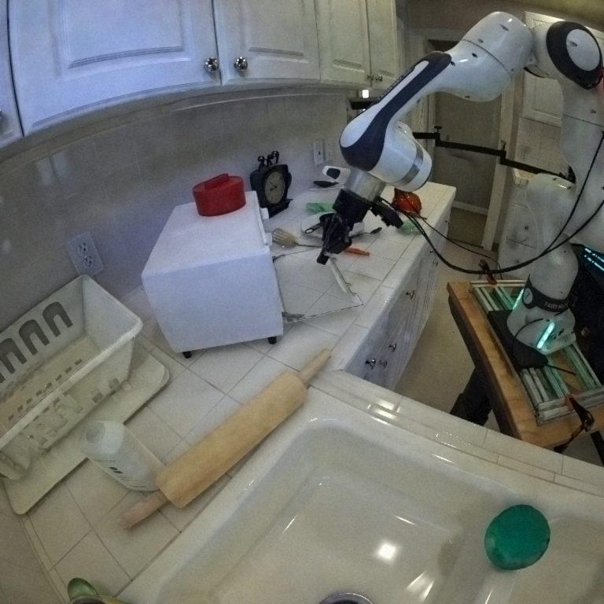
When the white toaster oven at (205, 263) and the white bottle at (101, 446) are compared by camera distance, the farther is the white toaster oven.
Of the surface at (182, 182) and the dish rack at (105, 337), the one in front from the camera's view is the dish rack at (105, 337).
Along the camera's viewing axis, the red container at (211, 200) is 60cm out.
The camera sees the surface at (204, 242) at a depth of 52cm.
